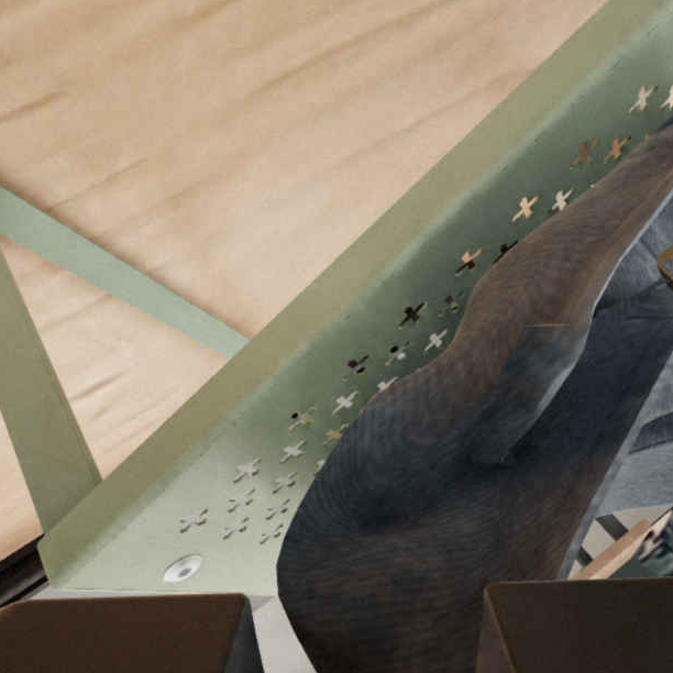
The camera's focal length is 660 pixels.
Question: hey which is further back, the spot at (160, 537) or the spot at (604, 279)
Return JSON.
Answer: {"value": "spot at (160, 537)"}

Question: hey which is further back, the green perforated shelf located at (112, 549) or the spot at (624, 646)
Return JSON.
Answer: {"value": "green perforated shelf located at (112, 549)"}

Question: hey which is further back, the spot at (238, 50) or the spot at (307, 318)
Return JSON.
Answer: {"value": "spot at (238, 50)"}

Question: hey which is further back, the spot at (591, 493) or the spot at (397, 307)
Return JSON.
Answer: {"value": "spot at (397, 307)"}

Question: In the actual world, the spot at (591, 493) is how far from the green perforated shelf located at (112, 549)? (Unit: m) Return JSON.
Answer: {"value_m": 0.095}

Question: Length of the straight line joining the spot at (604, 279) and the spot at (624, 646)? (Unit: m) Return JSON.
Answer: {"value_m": 0.045}

